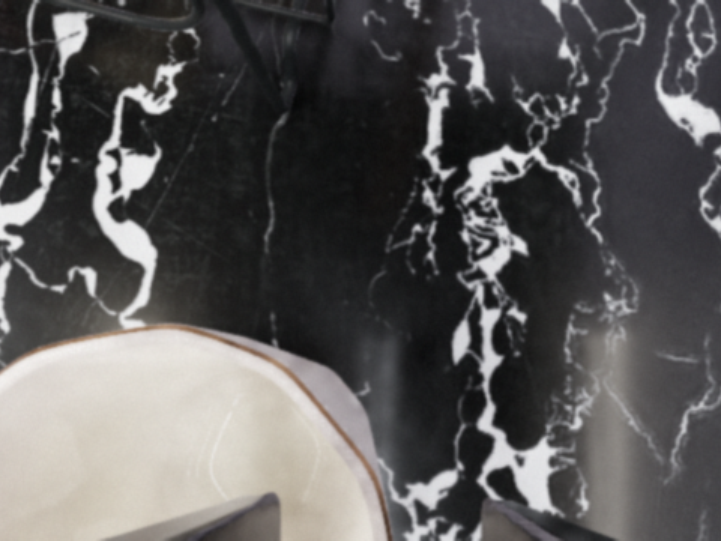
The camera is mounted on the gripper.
the black wire dish rack at pixel (295, 20) camera range: 203 millimetres
3D distance between the spot at pixel (123, 205) and the black wire dish rack at pixel (295, 20): 94 millimetres
the spot at pixel (257, 125) depth from viewpoint: 225 millimetres
distance from the spot at pixel (428, 337) to the spot at pixel (544, 199): 69 millimetres
the spot at pixel (123, 205) z distance from camera: 223 millimetres
distance between the spot at pixel (14, 531) and the spot at pixel (90, 392): 32 millimetres
the spot at pixel (14, 531) camera range: 127 millimetres
depth to the spot at pixel (90, 392): 131 millimetres
